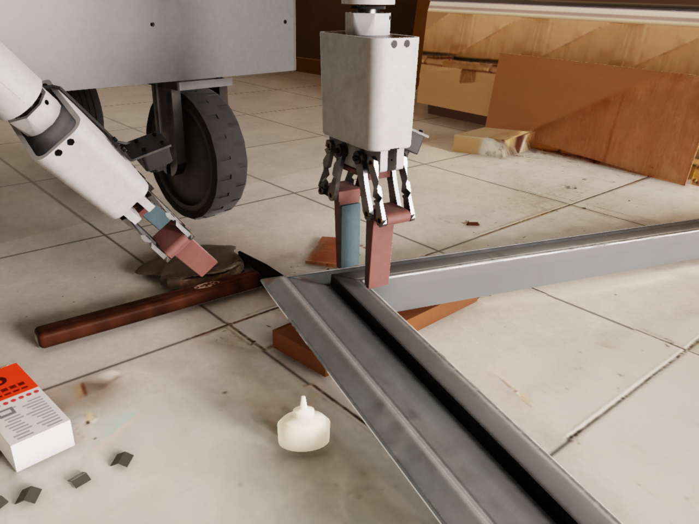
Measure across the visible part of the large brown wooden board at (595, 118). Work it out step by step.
Physical size ≈ 17.9 cm
Edge pixels: (587, 161), (606, 64)
Size in the image = √((606 - 587)² + (161 - 64)²) = 99 px
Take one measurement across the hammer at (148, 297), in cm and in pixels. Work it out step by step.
Physical size ≈ 23.6 cm
Edge pixels: (35, 328), (269, 265)
Size in the image = √((269 - 35)² + (328 - 265)²) = 242 px
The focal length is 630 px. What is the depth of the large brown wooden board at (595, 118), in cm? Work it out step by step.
Depth = focal length · physical size / size in the image = 630 · 17.9 / 99 = 113.9 cm
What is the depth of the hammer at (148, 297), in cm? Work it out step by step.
Depth = focal length · physical size / size in the image = 630 · 23.6 / 242 = 61.4 cm
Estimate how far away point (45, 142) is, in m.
0.441
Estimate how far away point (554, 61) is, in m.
1.234
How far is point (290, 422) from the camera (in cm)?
42.1
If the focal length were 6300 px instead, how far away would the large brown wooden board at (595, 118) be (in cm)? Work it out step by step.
Depth = focal length · physical size / size in the image = 6300 · 17.9 / 99 = 1139.1 cm
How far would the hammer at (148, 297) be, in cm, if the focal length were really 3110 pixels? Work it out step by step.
Depth = focal length · physical size / size in the image = 3110 · 23.6 / 242 = 303.3 cm
